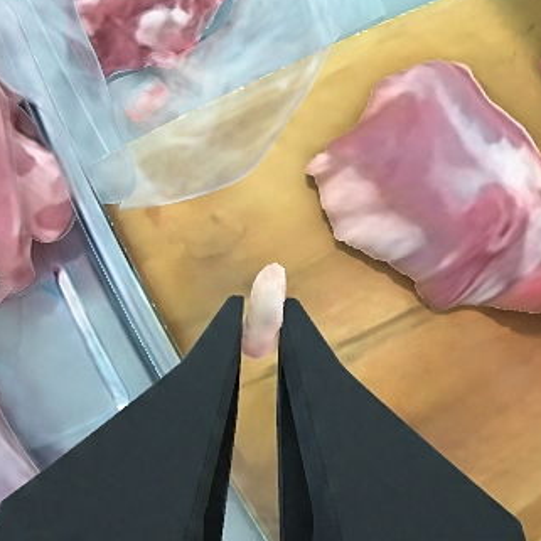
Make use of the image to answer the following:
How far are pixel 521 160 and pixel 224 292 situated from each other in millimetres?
166

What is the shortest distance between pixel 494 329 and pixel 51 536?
0.900ft

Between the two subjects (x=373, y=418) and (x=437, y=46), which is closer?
(x=373, y=418)

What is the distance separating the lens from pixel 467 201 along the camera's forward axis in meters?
0.244

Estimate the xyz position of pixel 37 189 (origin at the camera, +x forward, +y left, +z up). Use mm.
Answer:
(260, 121, 40)

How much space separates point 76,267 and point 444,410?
0.218 metres

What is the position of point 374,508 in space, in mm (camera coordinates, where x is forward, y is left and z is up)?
(51, -11, -25)

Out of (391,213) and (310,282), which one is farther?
(310,282)

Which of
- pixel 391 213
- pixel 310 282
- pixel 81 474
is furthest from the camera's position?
pixel 310 282

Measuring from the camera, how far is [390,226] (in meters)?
0.256

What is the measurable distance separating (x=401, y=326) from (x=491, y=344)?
0.053m

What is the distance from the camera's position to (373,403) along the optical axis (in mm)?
72

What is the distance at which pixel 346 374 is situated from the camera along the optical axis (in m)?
0.081

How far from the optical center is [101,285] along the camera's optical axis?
0.293 meters

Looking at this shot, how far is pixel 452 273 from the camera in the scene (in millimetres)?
257

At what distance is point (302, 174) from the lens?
0.276 meters

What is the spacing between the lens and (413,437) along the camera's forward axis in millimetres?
64
